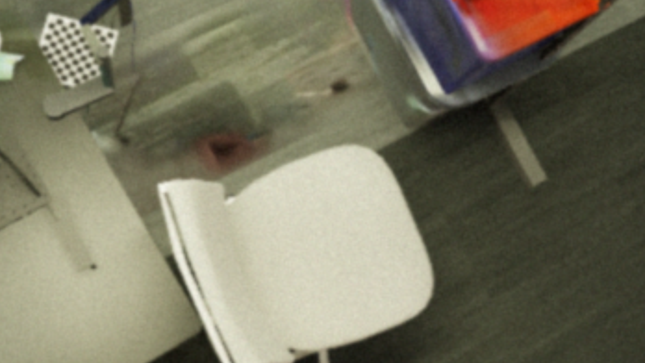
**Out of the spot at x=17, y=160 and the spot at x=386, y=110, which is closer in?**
The spot at x=17, y=160, it seems.

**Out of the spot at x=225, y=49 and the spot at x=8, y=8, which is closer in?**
The spot at x=8, y=8, it seems.

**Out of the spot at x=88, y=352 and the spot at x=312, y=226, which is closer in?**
The spot at x=88, y=352, it seems.

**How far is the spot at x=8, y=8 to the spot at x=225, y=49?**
About 0.99 m, straight-line.

